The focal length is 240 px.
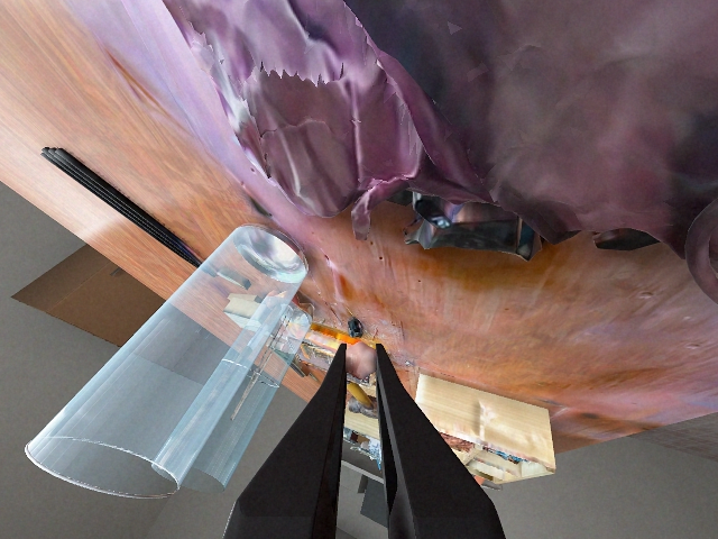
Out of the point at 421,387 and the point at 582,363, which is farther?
the point at 421,387

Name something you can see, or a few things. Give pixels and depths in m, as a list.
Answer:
- clear container (131,416): 0.107 m
- wooden compartment box (508,416): 0.265 m

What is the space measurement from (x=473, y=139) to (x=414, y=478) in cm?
8.9

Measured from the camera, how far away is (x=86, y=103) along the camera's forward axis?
151 millimetres

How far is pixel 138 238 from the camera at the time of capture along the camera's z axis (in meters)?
0.291

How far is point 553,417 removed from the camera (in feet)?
0.899

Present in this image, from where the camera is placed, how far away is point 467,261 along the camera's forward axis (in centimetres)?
14.3

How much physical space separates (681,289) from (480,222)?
10.1cm

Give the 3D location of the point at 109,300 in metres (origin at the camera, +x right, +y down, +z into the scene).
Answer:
(-1.431, 0.177, 1.396)

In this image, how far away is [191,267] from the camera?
1.002 ft

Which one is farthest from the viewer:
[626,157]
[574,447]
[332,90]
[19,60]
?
[574,447]

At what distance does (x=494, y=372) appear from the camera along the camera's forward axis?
24.0cm

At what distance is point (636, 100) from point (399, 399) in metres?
0.095

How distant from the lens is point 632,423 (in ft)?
0.735

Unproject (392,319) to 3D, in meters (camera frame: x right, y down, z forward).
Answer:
(0.031, 0.047, 0.229)

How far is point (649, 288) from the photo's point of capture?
0.384 feet

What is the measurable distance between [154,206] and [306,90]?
219 millimetres

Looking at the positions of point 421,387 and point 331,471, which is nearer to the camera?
point 331,471
